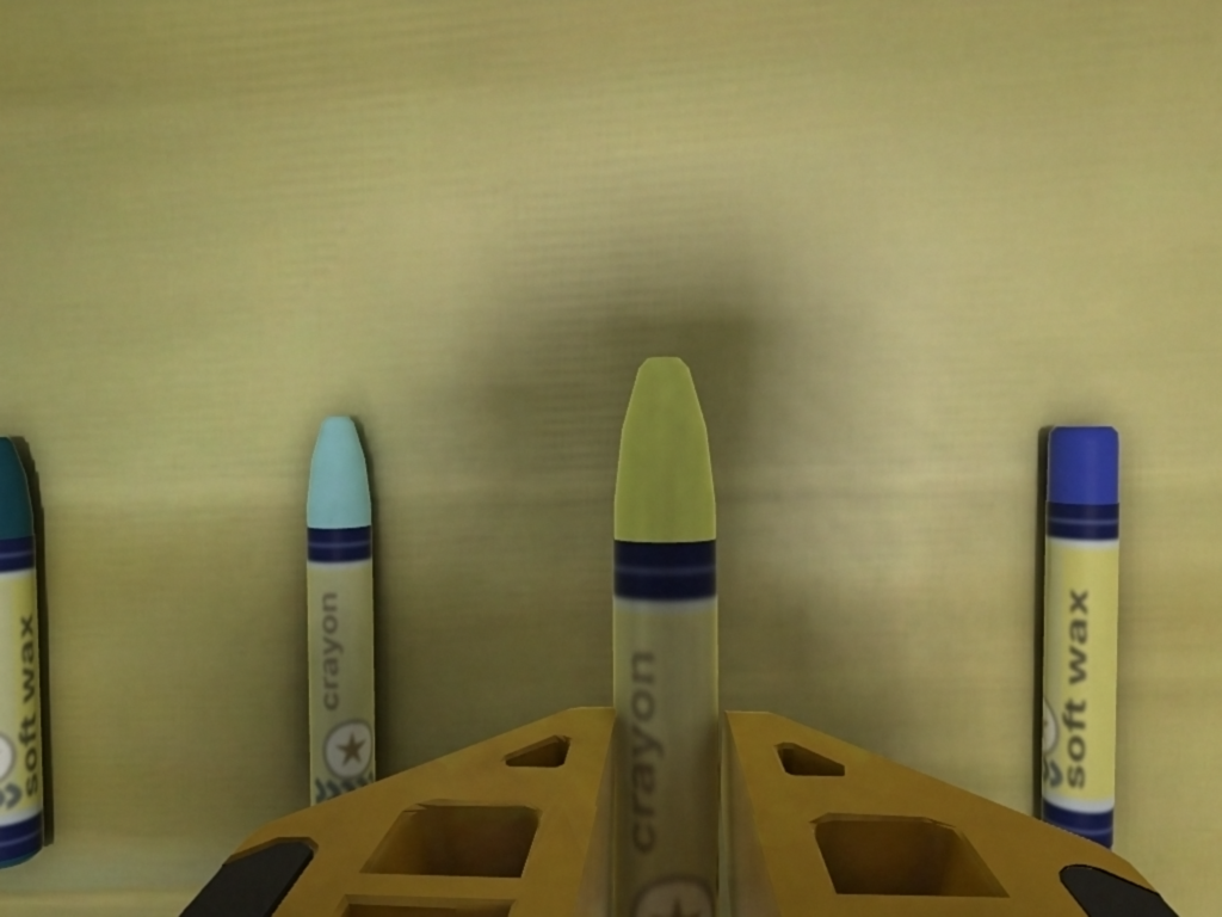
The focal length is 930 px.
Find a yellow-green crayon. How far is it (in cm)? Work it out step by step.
Location: (650, 792)
Edge pixels: (613, 637), (717, 636)
Size in the image = √((717 − 613)² + (637 − 636)²) = 104 px
Real size ≈ 1.0 cm
Depth = focal length × real size / size in the image = 930 × 1.0 / 104 = 8.9 cm
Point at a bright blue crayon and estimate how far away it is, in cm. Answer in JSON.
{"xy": [1088, 577], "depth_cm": 14.2}
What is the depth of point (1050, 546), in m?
0.15
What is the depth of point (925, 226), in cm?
15.1
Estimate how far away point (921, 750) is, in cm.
15.5
